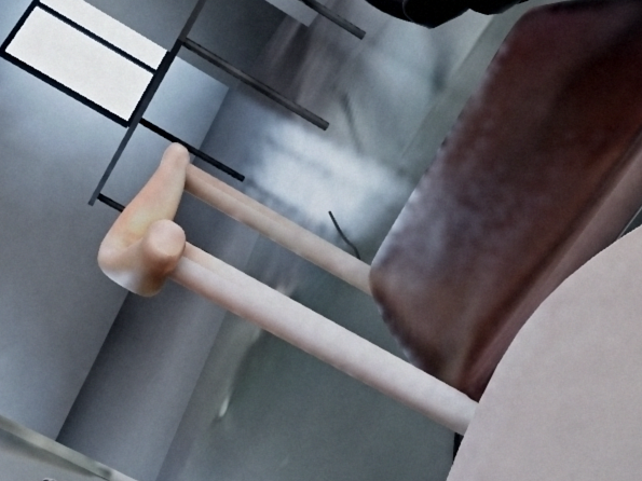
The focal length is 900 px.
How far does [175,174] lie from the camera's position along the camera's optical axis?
2.992 ft

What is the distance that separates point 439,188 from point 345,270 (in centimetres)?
14.6

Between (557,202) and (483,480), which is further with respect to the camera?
(557,202)

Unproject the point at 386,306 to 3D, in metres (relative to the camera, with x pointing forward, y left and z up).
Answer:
(0.869, -0.063, -0.064)

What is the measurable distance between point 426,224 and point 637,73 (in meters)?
0.270

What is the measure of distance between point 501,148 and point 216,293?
0.330 m

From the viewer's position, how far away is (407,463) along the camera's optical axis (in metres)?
1.658

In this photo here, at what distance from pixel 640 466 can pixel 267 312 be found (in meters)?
0.300

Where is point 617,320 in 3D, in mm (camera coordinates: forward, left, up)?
(425, -138, -38)

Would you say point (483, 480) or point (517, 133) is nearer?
point (483, 480)

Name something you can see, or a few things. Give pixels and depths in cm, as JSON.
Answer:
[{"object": "brown chair", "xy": [456, 303], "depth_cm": 72.3}]

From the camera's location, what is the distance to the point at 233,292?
0.600 m

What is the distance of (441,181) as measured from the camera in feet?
2.956

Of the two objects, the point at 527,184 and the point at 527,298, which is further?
the point at 527,184

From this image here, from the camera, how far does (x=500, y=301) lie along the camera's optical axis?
0.665 metres

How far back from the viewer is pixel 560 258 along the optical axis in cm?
62.9

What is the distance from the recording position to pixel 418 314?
0.787m

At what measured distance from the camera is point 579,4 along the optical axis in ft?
2.730
